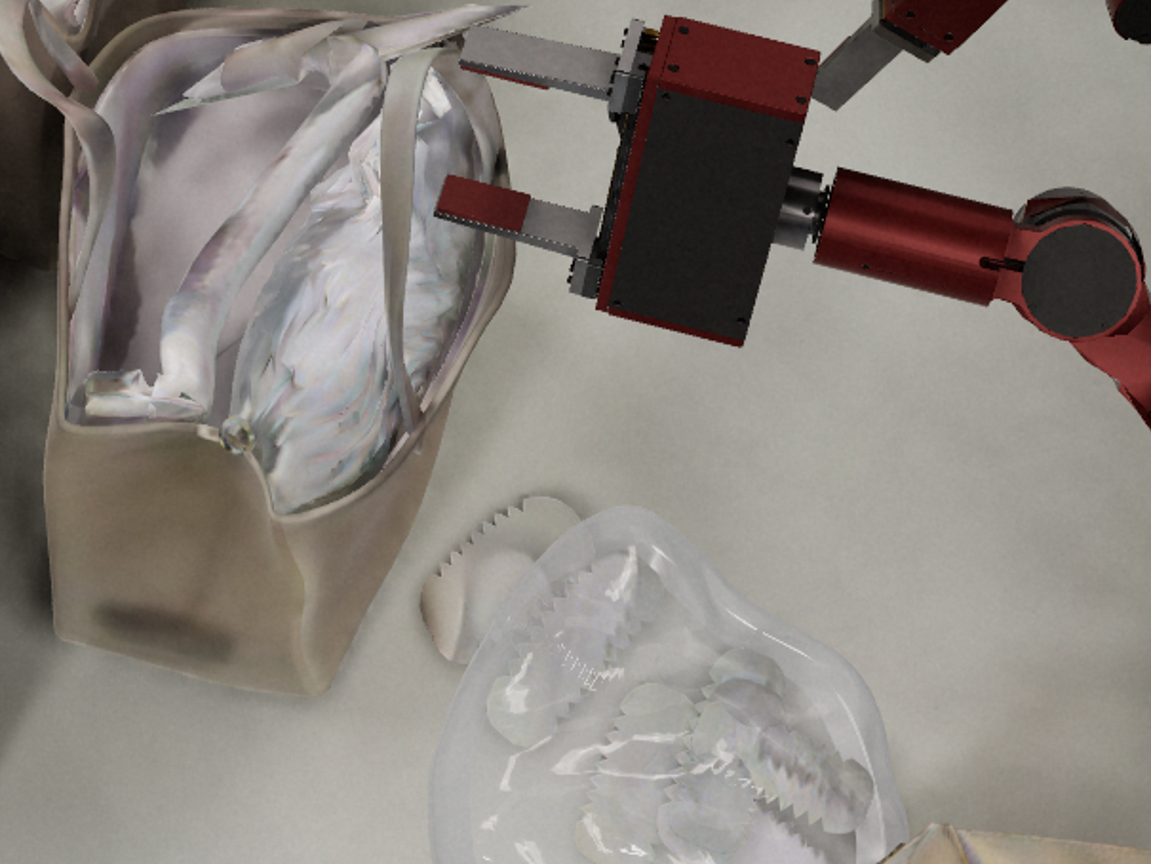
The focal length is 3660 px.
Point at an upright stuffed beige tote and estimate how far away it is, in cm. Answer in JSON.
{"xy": [252, 181], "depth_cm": 192.8}
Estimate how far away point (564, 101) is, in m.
2.201
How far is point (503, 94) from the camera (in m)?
2.200
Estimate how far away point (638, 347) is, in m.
2.142
